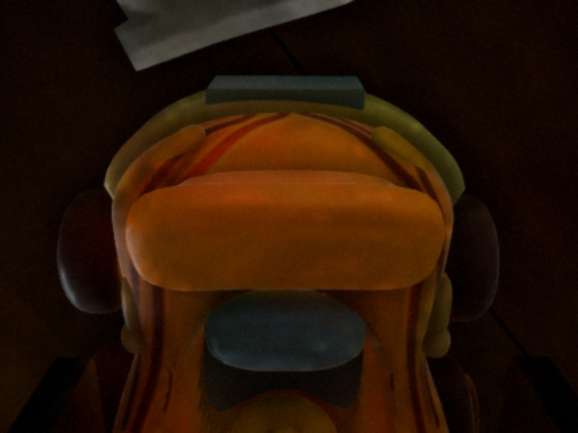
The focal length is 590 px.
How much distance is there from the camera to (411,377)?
0.114 metres

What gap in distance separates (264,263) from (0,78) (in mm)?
91

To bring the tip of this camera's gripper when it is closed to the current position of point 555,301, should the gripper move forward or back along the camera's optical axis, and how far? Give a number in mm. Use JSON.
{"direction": "forward", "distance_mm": 29}

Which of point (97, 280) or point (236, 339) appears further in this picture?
point (97, 280)

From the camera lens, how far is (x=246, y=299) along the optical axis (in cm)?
10.5

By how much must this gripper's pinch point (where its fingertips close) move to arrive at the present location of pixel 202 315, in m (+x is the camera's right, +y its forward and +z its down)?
(-0.018, -0.029, -0.015)

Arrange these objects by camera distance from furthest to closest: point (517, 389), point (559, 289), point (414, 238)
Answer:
point (559, 289)
point (517, 389)
point (414, 238)

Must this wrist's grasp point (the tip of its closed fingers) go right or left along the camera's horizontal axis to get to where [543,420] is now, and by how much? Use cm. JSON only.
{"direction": "right", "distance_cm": 4.2}

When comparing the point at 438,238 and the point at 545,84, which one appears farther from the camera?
the point at 545,84

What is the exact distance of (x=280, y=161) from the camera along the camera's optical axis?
103mm

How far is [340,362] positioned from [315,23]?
7.8 cm

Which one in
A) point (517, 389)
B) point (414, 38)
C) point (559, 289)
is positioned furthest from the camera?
point (559, 289)

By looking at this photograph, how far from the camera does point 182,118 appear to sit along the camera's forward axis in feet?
0.377

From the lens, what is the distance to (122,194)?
0.107 meters

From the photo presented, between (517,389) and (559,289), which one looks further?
(559,289)

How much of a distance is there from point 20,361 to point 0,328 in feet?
0.038

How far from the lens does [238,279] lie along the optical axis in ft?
0.307

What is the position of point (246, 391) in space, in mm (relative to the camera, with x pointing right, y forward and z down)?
(-9, 120, 35)

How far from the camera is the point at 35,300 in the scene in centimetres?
16.3

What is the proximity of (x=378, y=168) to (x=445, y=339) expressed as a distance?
36 mm

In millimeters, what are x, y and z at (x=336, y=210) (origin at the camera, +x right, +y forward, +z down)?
(7, 85, -1)

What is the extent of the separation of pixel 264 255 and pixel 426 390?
0.051 m

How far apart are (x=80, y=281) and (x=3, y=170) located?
0.043m

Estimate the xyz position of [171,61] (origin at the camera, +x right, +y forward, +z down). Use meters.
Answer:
(-0.028, 0.140, -0.037)

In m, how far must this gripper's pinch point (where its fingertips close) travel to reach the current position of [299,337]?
0.036

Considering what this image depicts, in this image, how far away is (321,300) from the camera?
0.105m

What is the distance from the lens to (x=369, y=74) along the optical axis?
5.55 inches
